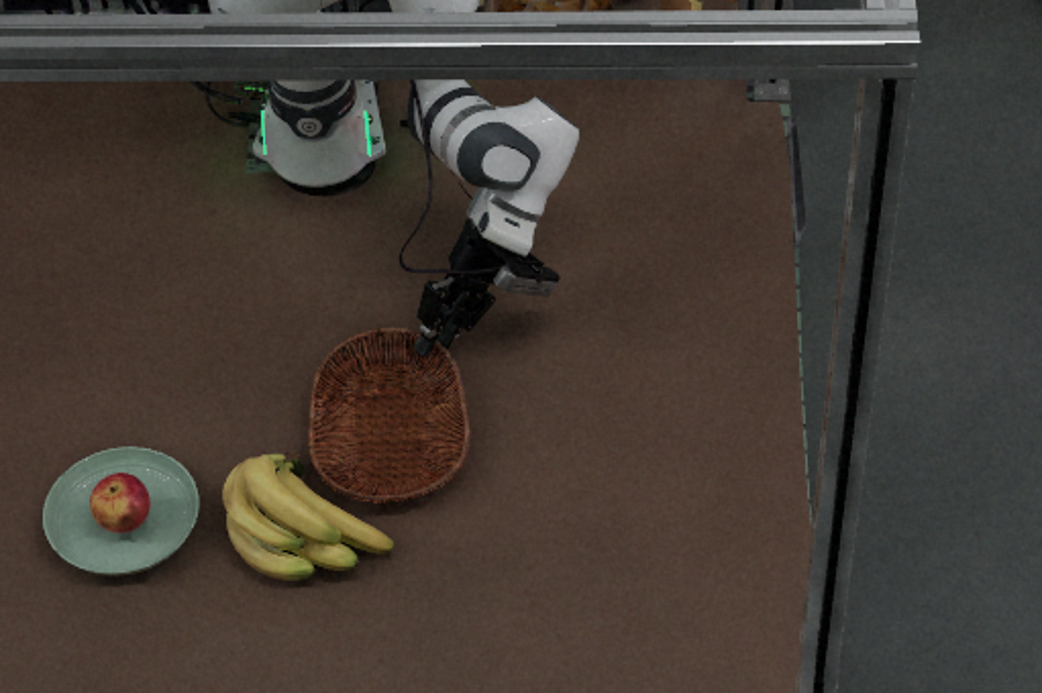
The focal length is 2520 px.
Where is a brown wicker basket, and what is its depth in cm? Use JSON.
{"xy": [427, 398], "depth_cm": 329.7}
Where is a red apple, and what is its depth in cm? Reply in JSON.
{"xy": [113, 494], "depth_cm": 314.6}
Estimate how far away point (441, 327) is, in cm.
327.5
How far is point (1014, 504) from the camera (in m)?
4.04
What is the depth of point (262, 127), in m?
3.59
